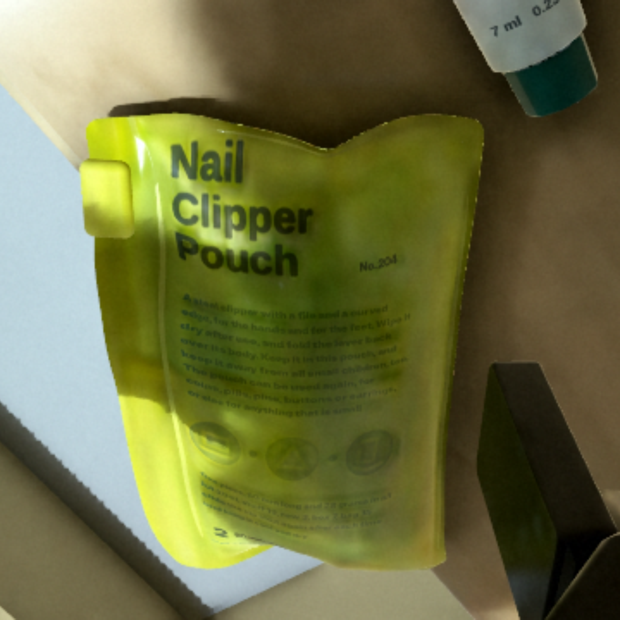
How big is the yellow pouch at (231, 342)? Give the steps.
Actual span ≈ 6.0 cm
Edges: (105, 342), (455, 342)
Span in pixels = 455 - 105 = 350 px
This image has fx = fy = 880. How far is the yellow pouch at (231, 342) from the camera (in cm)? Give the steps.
Depth = focal length × actual span / span in pixels = 880 × 6.0 / 350 = 15.1 cm
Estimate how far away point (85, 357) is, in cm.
41.5
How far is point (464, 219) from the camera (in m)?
0.14
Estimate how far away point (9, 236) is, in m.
0.39
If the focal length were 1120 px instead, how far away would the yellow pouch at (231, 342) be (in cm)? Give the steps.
Depth = focal length × actual span / span in pixels = 1120 × 6.0 / 350 = 19.2 cm
